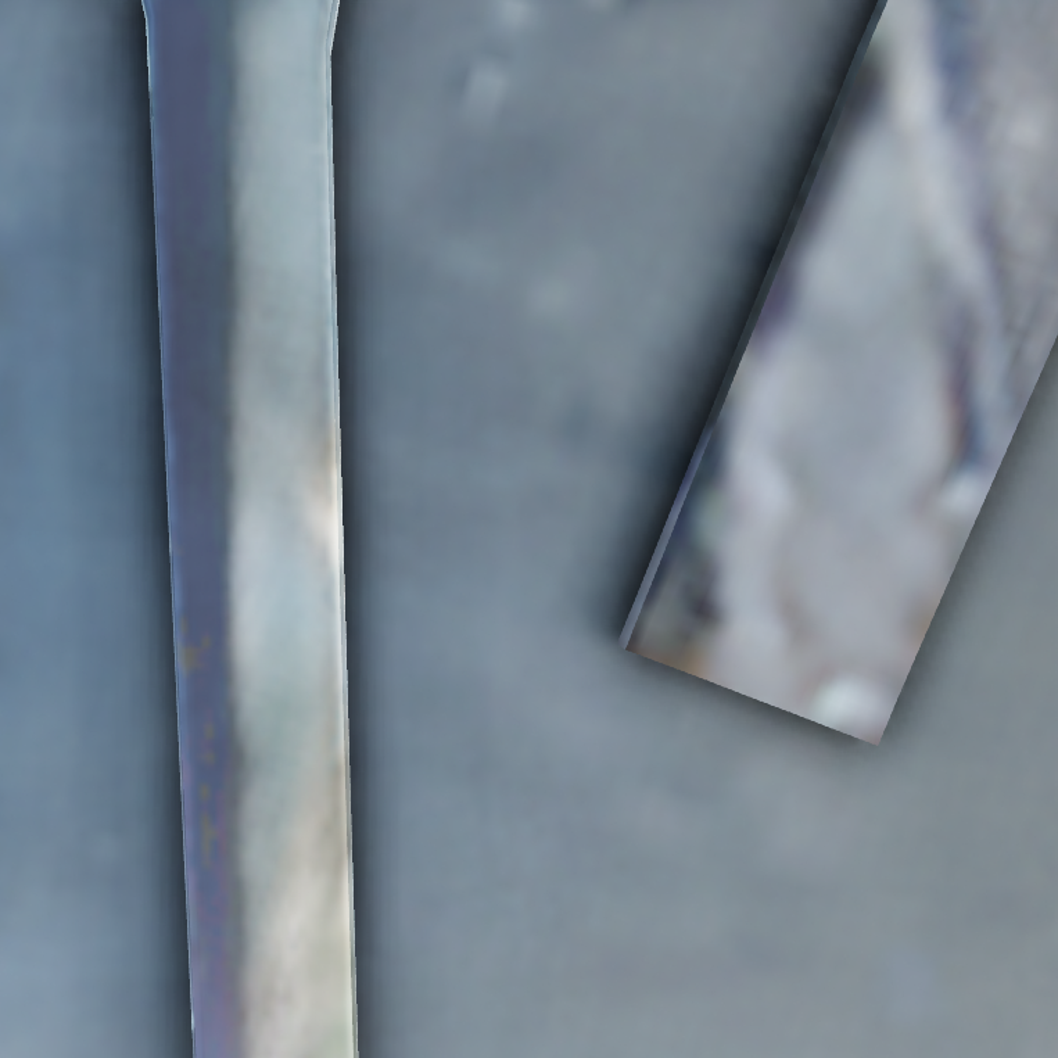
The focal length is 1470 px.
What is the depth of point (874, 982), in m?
0.12
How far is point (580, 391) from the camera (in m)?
0.12
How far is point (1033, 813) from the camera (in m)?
0.12
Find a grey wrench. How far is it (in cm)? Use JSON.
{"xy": [253, 739], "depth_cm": 11.6}
